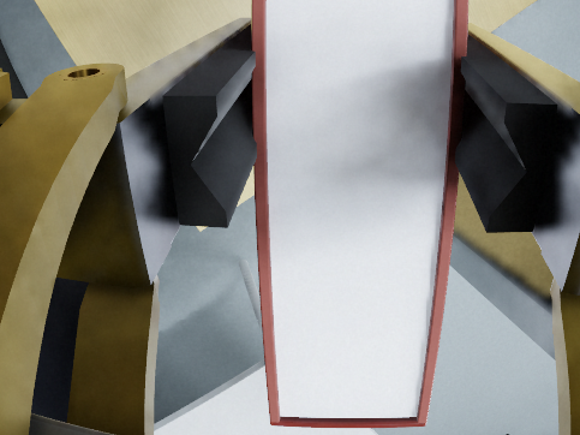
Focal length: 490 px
Tell me the distance from the viewpoint to pixel column 309, row 380. Answer in inches.
Answer:
4.6
Nearer to camera: pixel column 495, row 4, or pixel column 334, row 40?
Answer:
pixel column 334, row 40
I'd like the distance from the camera to the red book at column 324, row 35. Answer in inches.
Answer:
3.3
Which object has the greater depth, pixel column 300, row 327 or pixel column 207, row 207?
Answer:
pixel column 300, row 327
